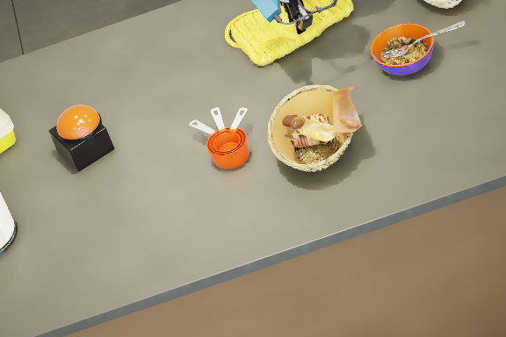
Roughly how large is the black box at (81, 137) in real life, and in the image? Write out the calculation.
Real size ≈ 13.6 cm
Endpoints: (64, 110), (96, 161)
Size in pixels = √((96 − 64)² + (161 − 110)²) = 60 px
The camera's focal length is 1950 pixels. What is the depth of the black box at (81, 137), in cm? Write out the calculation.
Depth = focal length × real size ÷ size in pixels = 1950 × 13.6 ÷ 60 = 442.0 cm
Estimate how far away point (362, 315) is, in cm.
447.0
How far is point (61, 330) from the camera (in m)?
4.072
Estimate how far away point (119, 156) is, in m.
4.413
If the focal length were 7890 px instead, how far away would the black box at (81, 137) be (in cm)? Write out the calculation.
Depth = focal length × real size ÷ size in pixels = 7890 × 13.6 ÷ 60 = 1788.4 cm
